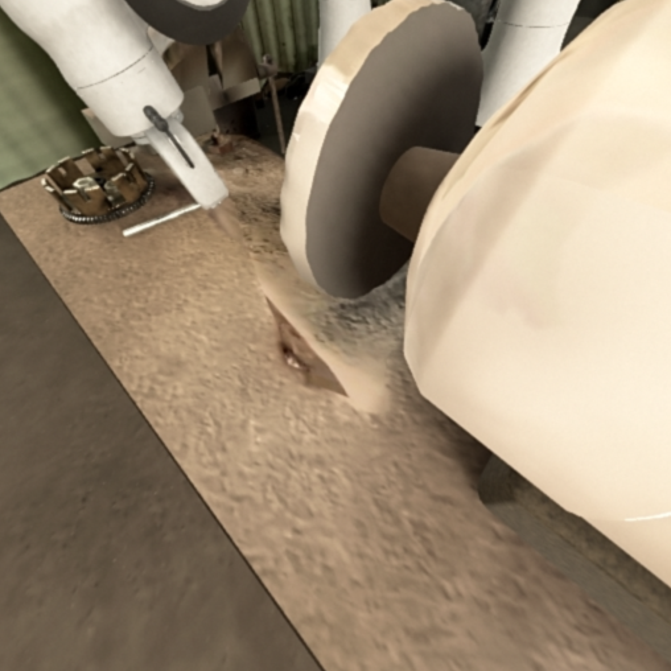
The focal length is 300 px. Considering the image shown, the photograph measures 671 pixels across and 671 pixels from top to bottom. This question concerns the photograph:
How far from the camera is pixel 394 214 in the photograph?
18.1 centimetres

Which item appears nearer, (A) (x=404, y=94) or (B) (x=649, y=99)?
(B) (x=649, y=99)

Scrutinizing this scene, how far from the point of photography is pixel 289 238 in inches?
6.37

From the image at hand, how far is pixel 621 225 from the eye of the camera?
0.220ft

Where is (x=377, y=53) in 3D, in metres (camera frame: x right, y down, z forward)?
(0.018, -0.124, 0.115)

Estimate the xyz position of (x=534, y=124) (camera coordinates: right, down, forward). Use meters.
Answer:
(0.056, -0.061, 0.078)

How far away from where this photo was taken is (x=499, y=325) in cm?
9.0

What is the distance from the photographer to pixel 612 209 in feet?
0.22

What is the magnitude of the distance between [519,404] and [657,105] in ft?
0.27

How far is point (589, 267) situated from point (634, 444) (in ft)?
0.15

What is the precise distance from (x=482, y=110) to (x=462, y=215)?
0.60 metres

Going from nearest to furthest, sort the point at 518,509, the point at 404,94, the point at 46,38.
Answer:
1. the point at 404,94
2. the point at 518,509
3. the point at 46,38

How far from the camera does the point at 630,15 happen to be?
72 mm

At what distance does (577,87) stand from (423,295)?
72mm

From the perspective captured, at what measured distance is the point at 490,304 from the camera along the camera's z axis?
8.9 cm

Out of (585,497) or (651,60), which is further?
(585,497)

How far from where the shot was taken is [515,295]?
8.4 cm

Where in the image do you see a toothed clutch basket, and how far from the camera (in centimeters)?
(114, 208), 34.7 centimeters
